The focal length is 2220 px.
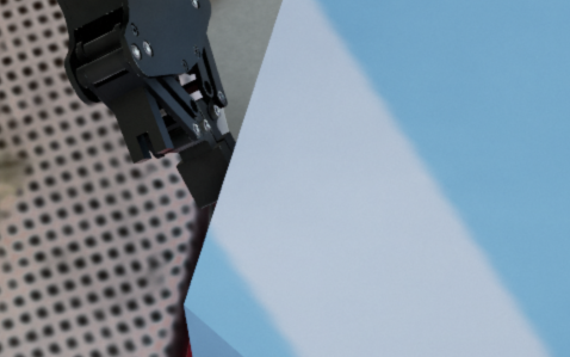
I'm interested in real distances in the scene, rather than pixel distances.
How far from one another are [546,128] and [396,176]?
0.06 metres

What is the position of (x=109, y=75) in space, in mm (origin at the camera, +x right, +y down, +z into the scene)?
(-59, -34, 741)

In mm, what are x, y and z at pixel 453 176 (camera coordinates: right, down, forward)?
(58, -1, 763)

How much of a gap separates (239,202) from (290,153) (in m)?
0.03

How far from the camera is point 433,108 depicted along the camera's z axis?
30.81 inches

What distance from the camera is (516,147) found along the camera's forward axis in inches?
30.27

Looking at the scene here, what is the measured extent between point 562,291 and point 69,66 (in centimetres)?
18.0

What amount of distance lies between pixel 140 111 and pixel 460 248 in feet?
0.38

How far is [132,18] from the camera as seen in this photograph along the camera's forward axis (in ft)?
2.45

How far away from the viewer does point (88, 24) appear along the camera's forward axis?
0.76m

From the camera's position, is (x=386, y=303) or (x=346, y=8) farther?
(x=346, y=8)

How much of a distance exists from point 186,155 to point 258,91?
0.116 feet

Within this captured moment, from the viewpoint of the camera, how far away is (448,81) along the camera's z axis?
790 mm

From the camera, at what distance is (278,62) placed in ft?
2.63

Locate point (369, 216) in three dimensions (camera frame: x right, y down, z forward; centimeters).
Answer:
(2.9, 1.3, 75.4)

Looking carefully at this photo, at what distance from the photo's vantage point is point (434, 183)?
29.97 inches

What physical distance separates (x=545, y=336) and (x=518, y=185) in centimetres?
6.3

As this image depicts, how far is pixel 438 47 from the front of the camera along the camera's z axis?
2.626 feet

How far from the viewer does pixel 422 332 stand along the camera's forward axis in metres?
0.72

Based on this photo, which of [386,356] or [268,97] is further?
[268,97]
